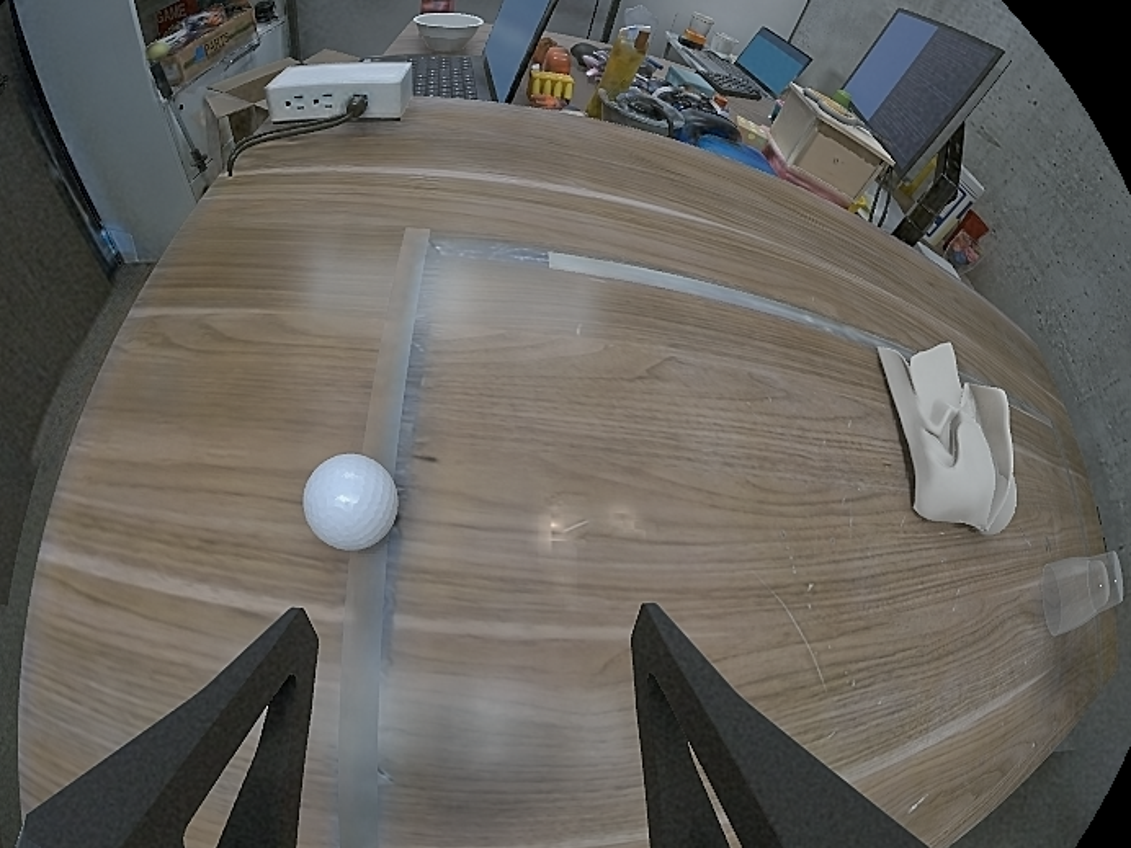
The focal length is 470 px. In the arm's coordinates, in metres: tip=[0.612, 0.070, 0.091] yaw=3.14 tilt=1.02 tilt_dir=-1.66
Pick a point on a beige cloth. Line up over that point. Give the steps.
Beige cloth: at (973, 441)
Spot straight below the gripper: (452, 642)
Offset right in the image ≈ 0.410 m
Offset up in the image ≈ 0.113 m
Image right, in the arm's axes = (cos(yaw), sin(yaw)) = (cos(3.14), sin(3.14)) = (-1.000, 0.002)
Image up, in the arm's axes = (-sin(yaw), cos(yaw)) = (-0.002, -1.000)
Move = offset right * image right + offset up * image up = 0.410 * (-1.000, 0.002) + 0.113 * (-0.002, -1.000) = (-0.410, -0.112) m
Target = tip + move = (0.612, 0.070) + (-0.410, -0.112) = (0.202, -0.042) m
Distance to move = sqrt((-0.410)^2 + (-0.112)^2) = 0.425 m
Lined up to begin with (within 0.02 m)? 0.425 >= 0.02, so no
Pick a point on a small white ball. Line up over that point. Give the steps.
Small white ball: at (355, 484)
Spot straight below the gripper: (452, 642)
Offset right in the image ≈ -0.042 m
Offset up in the image ≈ 0.059 m
Image right, in the arm's axes = (cos(yaw), sin(yaw)) = (cos(3.14), sin(3.14)) = (-1.000, 0.002)
Image up, in the arm's axes = (-sin(yaw), cos(yaw)) = (-0.002, -1.000)
Move = offset right * image right + offset up * image up = -0.042 * (-1.000, 0.002) + 0.059 * (-0.002, -1.000) = (0.042, -0.059) m
Target = tip + move = (0.612, 0.070) + (0.042, -0.059) = (0.654, 0.011) m
Distance to move = sqrt(0.042^2 + (-0.059)^2) = 0.072 m
Lined up to begin with (within 0.02 m)? 0.072 >= 0.02, so no
